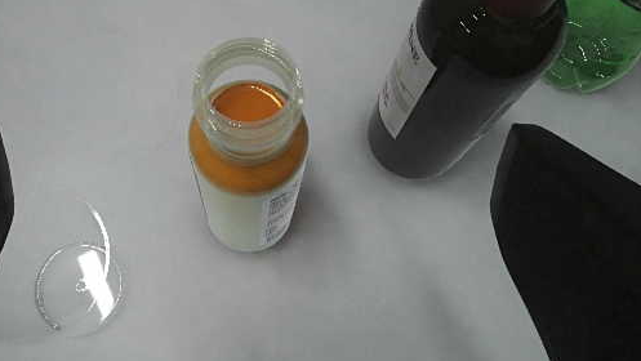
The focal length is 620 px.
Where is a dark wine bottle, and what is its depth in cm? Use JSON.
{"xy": [501, 29], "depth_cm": 24.3}
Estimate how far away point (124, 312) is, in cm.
36.7
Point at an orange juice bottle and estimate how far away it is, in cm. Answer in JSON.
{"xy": [236, 136], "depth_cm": 21.6}
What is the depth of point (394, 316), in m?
0.362
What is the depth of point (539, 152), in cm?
10.6
